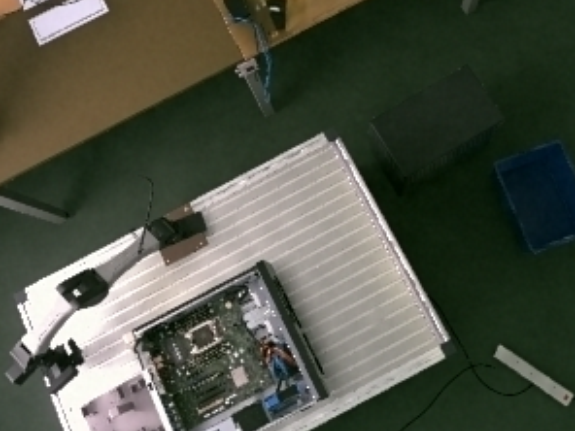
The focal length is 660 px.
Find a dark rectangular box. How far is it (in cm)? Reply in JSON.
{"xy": [439, 129], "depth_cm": 256.7}
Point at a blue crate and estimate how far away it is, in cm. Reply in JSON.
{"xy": [537, 220], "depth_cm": 287.6}
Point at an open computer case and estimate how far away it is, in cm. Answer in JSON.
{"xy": [175, 350], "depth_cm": 204.9}
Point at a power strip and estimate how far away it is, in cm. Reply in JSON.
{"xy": [558, 391], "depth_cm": 267.4}
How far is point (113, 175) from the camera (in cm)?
310.2
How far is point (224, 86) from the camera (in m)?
3.16
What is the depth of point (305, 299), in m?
2.08
